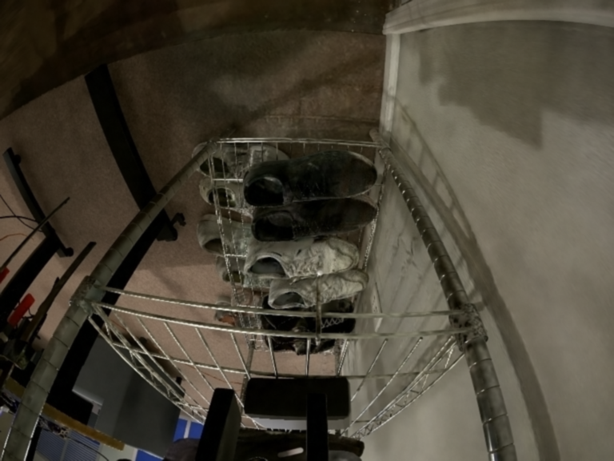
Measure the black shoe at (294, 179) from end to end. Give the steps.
Real size ≈ 26.9 cm
Endpoints: (243, 186), (376, 169)
Size in the image = √((376 - 243)² + (186 - 169)²) = 134 px
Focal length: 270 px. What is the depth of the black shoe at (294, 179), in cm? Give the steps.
Depth = focal length × real size / size in the image = 270 × 26.9 / 134 = 54.2 cm
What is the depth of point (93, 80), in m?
0.49
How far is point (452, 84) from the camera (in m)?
0.27
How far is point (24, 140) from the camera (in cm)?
61.9
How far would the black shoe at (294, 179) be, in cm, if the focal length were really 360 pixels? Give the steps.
Depth = focal length × real size / size in the image = 360 × 26.9 / 134 = 72.3 cm
